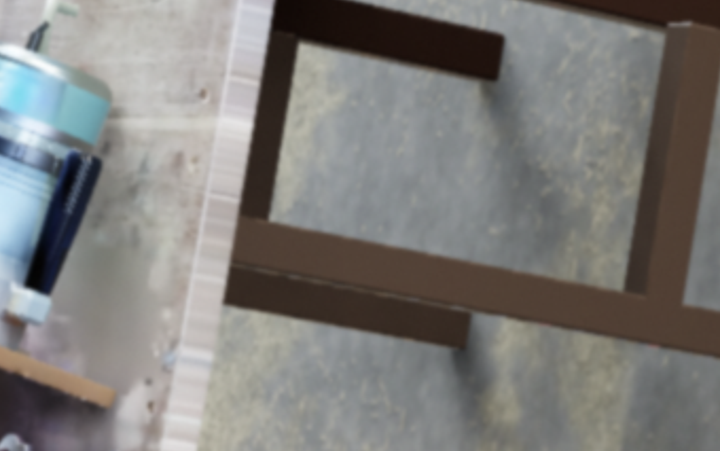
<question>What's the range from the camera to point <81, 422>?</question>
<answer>I'd say 3.90m.</answer>
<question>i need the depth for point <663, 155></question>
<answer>Looks like 4.28m.</answer>
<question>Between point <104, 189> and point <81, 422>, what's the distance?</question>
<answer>0.19m</answer>
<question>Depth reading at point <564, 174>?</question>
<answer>The depth is 4.99m.</answer>
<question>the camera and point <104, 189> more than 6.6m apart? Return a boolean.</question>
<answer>false</answer>
